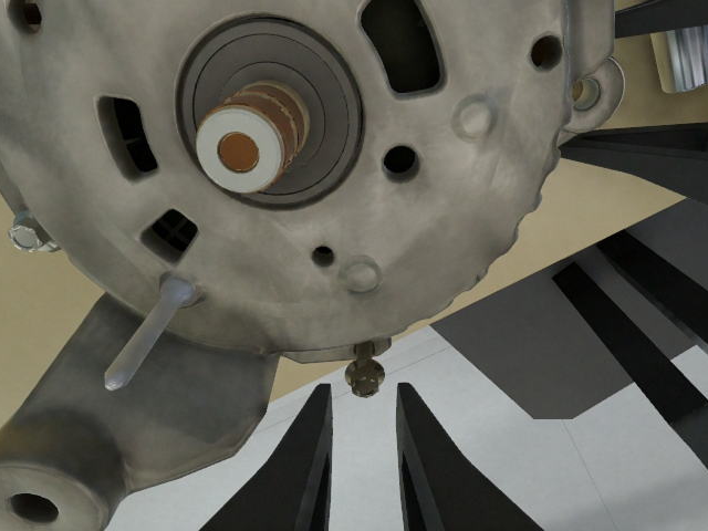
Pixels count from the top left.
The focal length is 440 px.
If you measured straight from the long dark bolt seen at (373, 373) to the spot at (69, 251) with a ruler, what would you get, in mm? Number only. 75
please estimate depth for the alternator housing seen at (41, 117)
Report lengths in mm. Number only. 85
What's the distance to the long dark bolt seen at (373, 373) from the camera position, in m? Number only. 0.112
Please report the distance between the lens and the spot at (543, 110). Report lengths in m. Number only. 0.083
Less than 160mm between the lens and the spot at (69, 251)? yes
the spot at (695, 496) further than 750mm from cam yes
